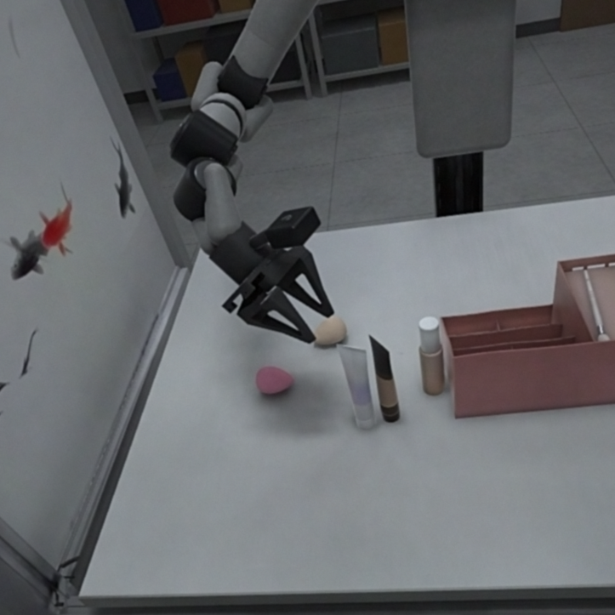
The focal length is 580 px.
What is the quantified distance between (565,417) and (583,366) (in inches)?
3.08

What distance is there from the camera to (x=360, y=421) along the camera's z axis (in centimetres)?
74.7

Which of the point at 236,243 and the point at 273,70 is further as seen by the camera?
the point at 273,70

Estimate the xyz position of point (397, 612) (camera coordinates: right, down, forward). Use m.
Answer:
(0.099, 0.336, 0.616)

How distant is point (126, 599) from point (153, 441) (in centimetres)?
22.5

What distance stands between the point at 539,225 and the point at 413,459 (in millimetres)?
538

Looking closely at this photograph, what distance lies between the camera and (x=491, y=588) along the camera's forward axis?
1.864 feet

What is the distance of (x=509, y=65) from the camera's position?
980 mm

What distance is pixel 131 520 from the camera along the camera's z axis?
723 mm

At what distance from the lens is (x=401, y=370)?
828 millimetres

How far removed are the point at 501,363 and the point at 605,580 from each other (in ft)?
0.819

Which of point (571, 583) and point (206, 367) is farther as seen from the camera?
point (206, 367)

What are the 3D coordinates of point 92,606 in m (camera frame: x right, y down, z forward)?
(-0.252, 0.350, 0.665)

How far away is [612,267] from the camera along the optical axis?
76.8 centimetres

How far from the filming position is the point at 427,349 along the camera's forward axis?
0.728 meters

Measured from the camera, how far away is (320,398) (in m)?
0.818

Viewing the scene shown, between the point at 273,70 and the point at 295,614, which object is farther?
the point at 273,70
